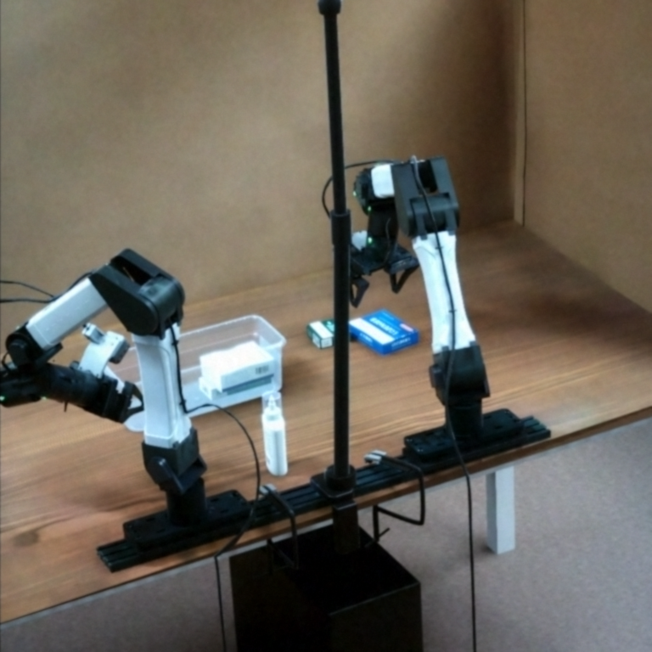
[request] depth check: the spot at pixel (618, 649) vs the white bottle near (273, 446), which is farther
[reply] spot at pixel (618, 649)
[request] what's the real distance the white bottle near (273, 446) to the spot at pixel (263, 601)
Use feet. Number only.
[reply] 1.9
[request] Is the spot at pixel (127, 80) less than 5.3 feet from the camera?
[reply] No
[request] camera to the spot at pixel (528, 559) longer than camera to the spot at pixel (396, 268)?
[reply] Yes
